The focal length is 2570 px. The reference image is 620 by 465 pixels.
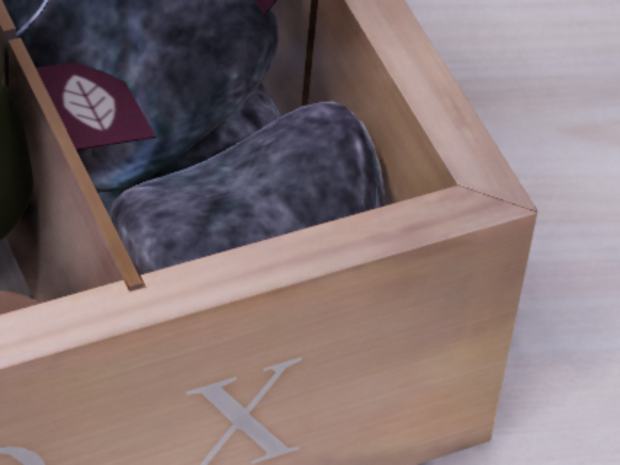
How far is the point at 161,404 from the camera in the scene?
49.3 cm

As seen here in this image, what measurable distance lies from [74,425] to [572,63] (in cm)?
19.8

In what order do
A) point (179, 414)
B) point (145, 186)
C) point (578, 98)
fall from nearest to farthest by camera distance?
point (179, 414) < point (145, 186) < point (578, 98)

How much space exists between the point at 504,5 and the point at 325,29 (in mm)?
107

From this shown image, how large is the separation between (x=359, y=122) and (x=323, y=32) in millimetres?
27

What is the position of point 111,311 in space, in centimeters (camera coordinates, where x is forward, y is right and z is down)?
(47.5, -3.7, 1.5)

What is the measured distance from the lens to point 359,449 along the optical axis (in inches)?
21.04

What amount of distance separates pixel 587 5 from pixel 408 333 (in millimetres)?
164

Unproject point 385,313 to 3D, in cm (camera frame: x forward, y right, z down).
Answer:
(50.2, 1.5, 1.6)

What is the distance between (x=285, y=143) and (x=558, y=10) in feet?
0.443

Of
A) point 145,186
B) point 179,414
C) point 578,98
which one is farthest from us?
point 578,98

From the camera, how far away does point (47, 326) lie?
1.546ft

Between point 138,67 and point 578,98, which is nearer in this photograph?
point 138,67

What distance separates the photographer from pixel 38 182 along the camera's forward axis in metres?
0.527

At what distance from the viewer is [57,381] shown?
0.474 metres

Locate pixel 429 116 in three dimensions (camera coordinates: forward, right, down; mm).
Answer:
(513, 24, -23)

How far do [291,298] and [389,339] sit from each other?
3.2 centimetres

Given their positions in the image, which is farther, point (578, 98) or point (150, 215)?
point (578, 98)

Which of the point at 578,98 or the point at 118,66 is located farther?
the point at 578,98

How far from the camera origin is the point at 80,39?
1.800 feet

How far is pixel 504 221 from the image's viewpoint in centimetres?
49.6

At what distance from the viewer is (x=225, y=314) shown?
18.91 inches

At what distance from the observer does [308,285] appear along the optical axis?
1.589 ft
